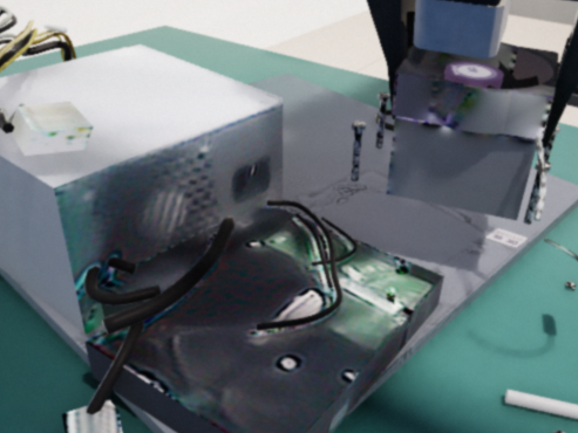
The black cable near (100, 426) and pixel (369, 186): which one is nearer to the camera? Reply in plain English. When the black cable near (100, 426) and pixel (369, 186) are compared by distance to the camera, the closer is the black cable near (100, 426).
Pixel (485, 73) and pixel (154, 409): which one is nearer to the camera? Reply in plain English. When pixel (485, 73) and pixel (154, 409) are compared by distance to the camera, the closer is pixel (154, 409).
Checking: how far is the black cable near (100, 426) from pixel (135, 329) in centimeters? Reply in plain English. Going straight from the black cable near (100, 426) to pixel (135, 329) covers 4.3 centimetres.
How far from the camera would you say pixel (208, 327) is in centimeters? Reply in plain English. Seen from the camera, pixel (208, 327) lies at a depth of 27.8 centimetres.
